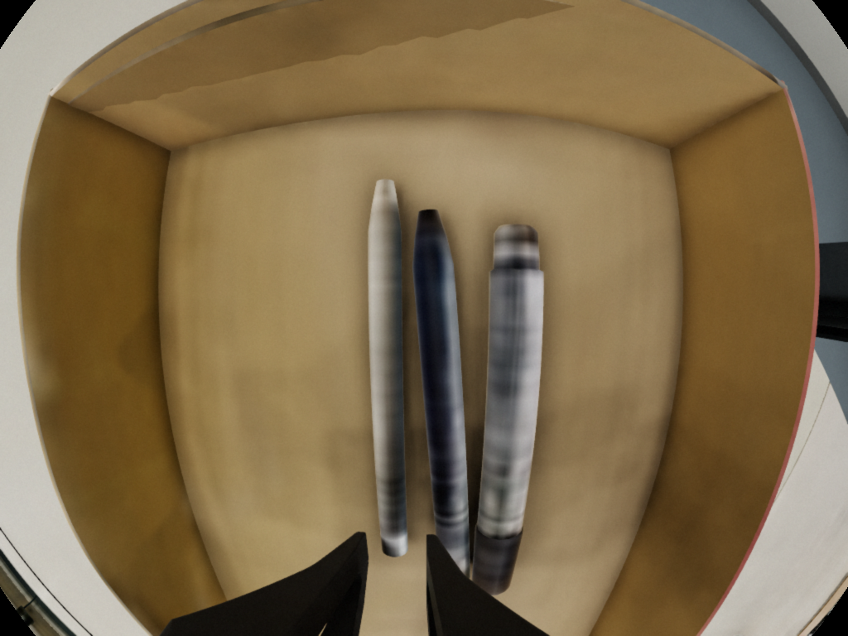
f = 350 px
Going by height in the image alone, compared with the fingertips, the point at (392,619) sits lower.
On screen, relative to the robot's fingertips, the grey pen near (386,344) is higher.
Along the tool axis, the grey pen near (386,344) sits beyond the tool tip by 0.014 m.
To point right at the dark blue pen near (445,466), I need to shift 0.016 m right and 0.026 m up.
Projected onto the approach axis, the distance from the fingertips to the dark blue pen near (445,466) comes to 0.012 m.
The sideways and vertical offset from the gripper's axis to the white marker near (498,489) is 0.034 m right and 0.018 m up.
